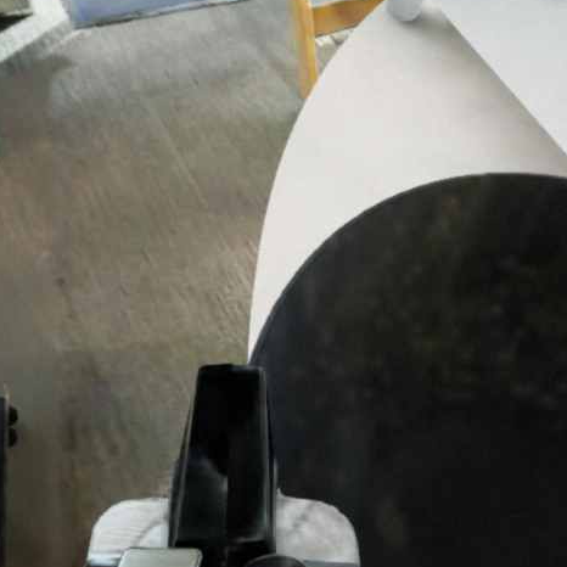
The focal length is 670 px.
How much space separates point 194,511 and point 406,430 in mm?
116

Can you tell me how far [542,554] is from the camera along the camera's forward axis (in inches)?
7.34

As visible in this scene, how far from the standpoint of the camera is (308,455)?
17.7cm

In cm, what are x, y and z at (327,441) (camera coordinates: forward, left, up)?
(18.4, -1.2, -4.3)

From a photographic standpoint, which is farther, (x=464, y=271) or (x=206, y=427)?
(x=464, y=271)

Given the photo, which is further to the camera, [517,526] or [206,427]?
[517,526]

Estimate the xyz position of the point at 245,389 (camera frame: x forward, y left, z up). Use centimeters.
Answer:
(11.4, 0.7, -1.8)

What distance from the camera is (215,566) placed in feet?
0.310

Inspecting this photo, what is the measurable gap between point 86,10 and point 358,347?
5.315ft

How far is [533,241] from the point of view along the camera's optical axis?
0.637 ft

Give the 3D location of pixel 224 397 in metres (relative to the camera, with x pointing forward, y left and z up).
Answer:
(0.113, 0.010, -0.019)

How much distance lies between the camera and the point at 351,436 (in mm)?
190

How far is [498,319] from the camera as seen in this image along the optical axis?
0.208 m

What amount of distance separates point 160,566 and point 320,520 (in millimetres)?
27

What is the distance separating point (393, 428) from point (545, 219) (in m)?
0.075

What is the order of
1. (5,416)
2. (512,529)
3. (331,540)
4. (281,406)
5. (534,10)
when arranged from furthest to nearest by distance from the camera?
(5,416) → (534,10) → (512,529) → (281,406) → (331,540)

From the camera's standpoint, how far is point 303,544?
0.307 ft

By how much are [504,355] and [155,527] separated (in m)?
0.145

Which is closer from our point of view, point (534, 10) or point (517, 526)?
point (517, 526)

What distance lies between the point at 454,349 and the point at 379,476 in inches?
1.83

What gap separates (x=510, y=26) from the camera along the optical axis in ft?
1.011

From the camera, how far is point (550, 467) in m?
0.201

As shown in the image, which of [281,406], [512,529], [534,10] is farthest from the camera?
[534,10]
